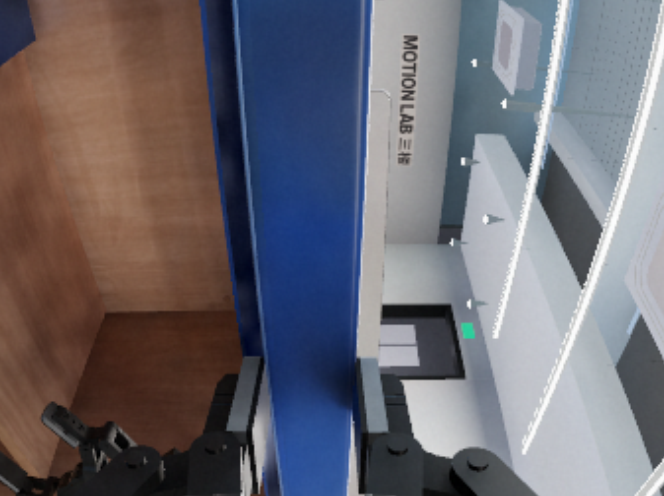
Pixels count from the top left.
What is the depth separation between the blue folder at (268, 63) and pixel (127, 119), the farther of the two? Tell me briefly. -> Roughly 69.0 centimetres farther from the camera.
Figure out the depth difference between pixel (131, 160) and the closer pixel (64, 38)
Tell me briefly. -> Approximately 12.6 centimetres.
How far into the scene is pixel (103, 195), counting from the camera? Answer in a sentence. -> Pixel (103, 195) sits about 87.8 centimetres away.
